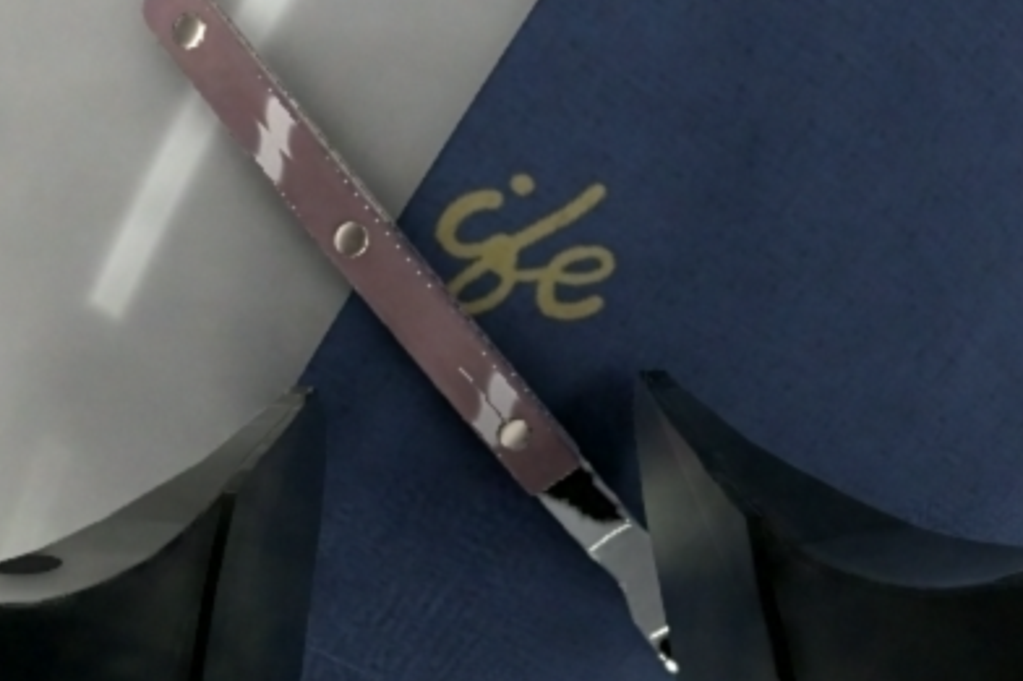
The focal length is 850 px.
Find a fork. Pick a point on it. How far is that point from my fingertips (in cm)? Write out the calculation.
Where the fingertips would meet: at (475, 367), depth ~ 14.1 cm
Fork: at (400, 283), depth ~ 14.5 cm
Ahead = object depth - fingertip depth = 14.5 - 14.1 = 0.4 cm
Right of the fingertips ~ -1.3 cm
Down from the fingertips ~ -1.4 cm
Distance = sqrt(ahead**2 + right**2 + down**2) = sqrt(0.4**2 + (-1.3)**2 + (-1.4)**2) = 2.0 cm
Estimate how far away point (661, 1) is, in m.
0.141
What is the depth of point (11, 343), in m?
0.159
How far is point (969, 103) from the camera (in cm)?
14.6
